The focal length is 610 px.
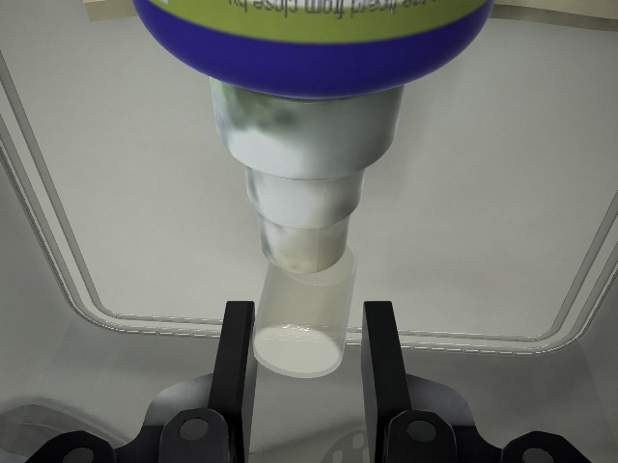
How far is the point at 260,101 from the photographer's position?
84 mm

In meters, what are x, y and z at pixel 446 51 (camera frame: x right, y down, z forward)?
(0.016, -0.022, 0.073)

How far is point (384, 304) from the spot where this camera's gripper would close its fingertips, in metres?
0.021

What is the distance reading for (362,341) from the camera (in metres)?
0.152

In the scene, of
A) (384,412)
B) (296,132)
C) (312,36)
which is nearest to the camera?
(312,36)

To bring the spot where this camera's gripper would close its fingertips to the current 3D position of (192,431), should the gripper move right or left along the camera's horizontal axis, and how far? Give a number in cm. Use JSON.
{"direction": "left", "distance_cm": 2.0}

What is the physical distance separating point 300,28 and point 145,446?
8.3 centimetres

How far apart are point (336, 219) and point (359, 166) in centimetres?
1.6

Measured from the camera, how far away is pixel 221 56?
0.070 meters

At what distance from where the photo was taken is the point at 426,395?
0.124 meters

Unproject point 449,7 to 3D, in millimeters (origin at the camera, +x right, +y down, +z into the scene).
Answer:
(16, -25, 68)

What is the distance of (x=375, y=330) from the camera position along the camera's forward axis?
0.450 ft

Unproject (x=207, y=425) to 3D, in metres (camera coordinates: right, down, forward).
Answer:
(-0.018, 0.035, 0.109)

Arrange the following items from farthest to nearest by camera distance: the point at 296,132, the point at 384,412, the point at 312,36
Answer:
the point at 384,412 > the point at 296,132 > the point at 312,36

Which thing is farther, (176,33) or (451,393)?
(451,393)

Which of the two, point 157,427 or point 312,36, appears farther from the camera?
point 157,427

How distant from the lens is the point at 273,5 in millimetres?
63

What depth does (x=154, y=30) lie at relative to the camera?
0.246 feet

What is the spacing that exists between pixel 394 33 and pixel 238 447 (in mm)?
87

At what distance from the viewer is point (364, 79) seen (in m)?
0.071

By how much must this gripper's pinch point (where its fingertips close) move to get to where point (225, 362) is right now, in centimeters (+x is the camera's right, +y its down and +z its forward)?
(-1.7, 0.2, -2.6)

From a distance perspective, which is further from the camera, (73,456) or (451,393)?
(451,393)

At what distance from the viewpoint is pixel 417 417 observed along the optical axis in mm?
111

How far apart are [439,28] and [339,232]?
5.1 centimetres

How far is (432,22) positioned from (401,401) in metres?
0.075
